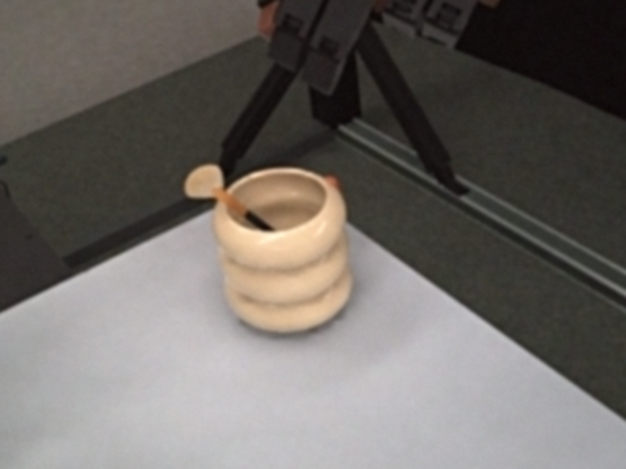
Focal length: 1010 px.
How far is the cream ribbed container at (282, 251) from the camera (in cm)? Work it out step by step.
True span ≈ 13.3 cm
Edge pixels: (274, 169), (290, 330)
Apparent span = √((290 − 274)² + (330 − 169)²) = 162 px
Depth = focal length × true span / apparent span = 1010 × 13.3 / 162 = 82.9 cm
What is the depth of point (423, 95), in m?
2.29
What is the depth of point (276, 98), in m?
2.05
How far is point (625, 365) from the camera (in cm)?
153.3
